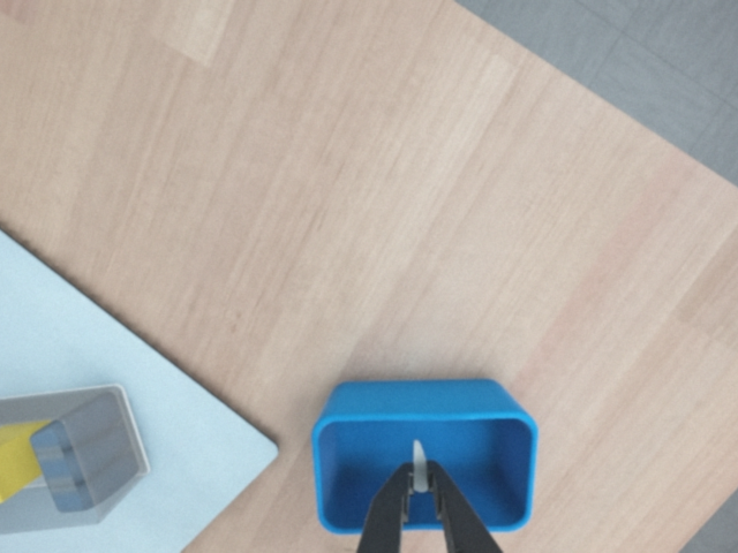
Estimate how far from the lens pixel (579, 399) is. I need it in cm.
13.7 centimeters.
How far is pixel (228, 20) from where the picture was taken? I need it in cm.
11.9 centimeters.
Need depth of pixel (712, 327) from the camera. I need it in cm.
12.5 centimeters.
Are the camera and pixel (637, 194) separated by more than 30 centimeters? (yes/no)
No.
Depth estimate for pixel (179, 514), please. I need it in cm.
16.1 centimeters.
